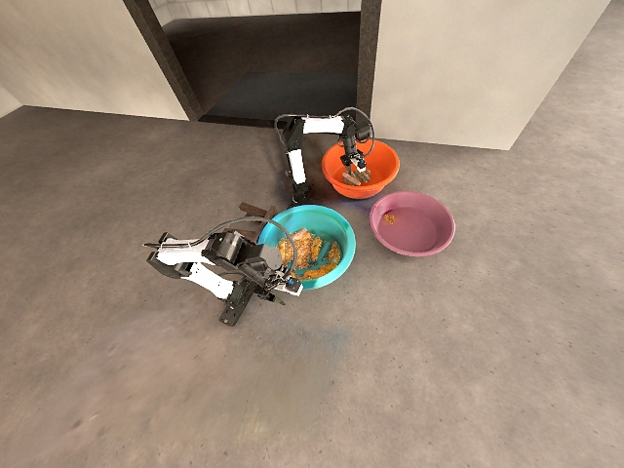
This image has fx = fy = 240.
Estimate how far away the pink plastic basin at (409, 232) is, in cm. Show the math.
Actual size ≈ 36.7 cm
Opposite edges: (369, 223), (454, 223)
Size in pixels = 454 - 369 = 85 px
Depth = focal length × actual size / size in pixels = 240 × 36.7 / 85 = 103.6 cm
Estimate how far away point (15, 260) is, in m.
1.309
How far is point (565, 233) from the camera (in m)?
1.054
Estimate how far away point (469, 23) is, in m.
1.015
